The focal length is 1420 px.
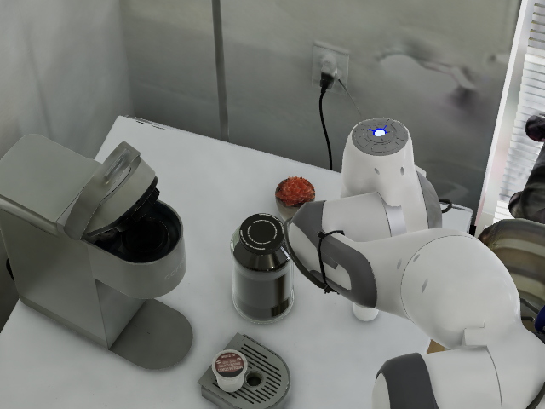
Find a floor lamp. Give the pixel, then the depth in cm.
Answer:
[220,103], 238.7 cm

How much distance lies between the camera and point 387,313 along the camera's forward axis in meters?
2.098

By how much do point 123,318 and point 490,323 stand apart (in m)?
0.814

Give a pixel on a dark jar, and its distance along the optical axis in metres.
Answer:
(264, 273), 1.973 metres

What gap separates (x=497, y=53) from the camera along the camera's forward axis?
8.113 ft

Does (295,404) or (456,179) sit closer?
(295,404)

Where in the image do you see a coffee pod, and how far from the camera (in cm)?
[226, 374], 196.1 cm

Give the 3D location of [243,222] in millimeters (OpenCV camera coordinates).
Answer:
(-40, 26, 1978)

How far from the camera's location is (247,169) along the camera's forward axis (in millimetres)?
2255

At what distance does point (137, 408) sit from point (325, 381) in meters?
0.271

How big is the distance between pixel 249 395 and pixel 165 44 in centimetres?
98.7

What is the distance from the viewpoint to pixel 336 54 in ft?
8.592

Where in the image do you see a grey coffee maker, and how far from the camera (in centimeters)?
(81, 251), 186.5 centimeters

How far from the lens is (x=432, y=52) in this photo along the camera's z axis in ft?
8.301

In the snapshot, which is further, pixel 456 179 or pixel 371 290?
pixel 456 179

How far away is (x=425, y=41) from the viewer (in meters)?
2.514

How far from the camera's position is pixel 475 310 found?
4.477 ft

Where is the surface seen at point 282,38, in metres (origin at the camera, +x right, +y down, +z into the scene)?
(0.018, -0.309, 2.644)

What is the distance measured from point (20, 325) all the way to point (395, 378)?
903 mm

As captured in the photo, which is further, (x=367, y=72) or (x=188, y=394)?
(x=367, y=72)

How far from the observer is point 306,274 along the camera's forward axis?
166.3 cm
